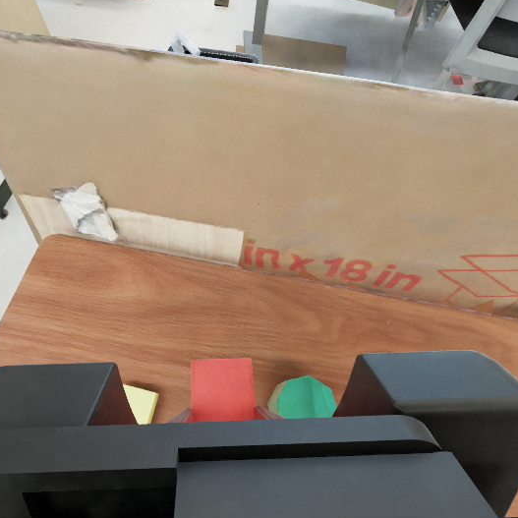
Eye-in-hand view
> how far up or down should you move the gripper, in its own frame, to line up on the crumpled white wrapper near 86,209? Reply in plain English.
According to the wrist camera, the crumpled white wrapper near 86,209 sits relative to the claw's center line at 4.2 cm up.
> The gripper must shift which way to line up with the crumpled white wrapper near 86,209, left or right? Reply in plain English.
Compared with the jaws, the crumpled white wrapper near 86,209 is off to the left.
> Estimate how far from the lens the crumpled white wrapper near 86,209 is. Reply in plain English.
The crumpled white wrapper near 86,209 has a depth from the camera of 29.9 cm.
